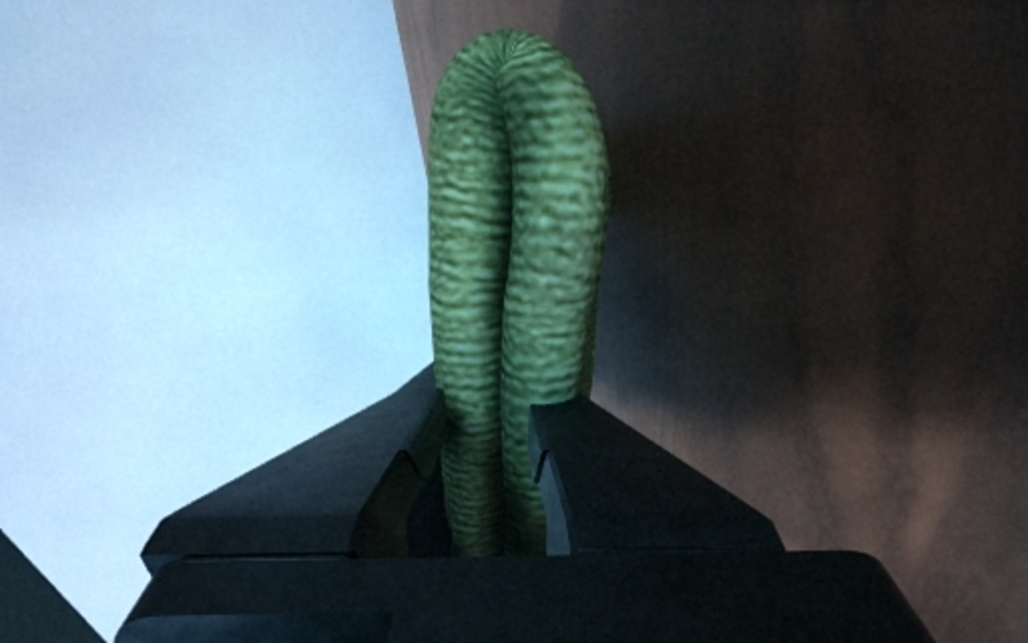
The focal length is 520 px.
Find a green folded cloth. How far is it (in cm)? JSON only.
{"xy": [515, 173], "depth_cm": 7.6}
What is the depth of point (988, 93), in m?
0.08
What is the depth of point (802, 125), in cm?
11.1
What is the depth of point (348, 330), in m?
0.41
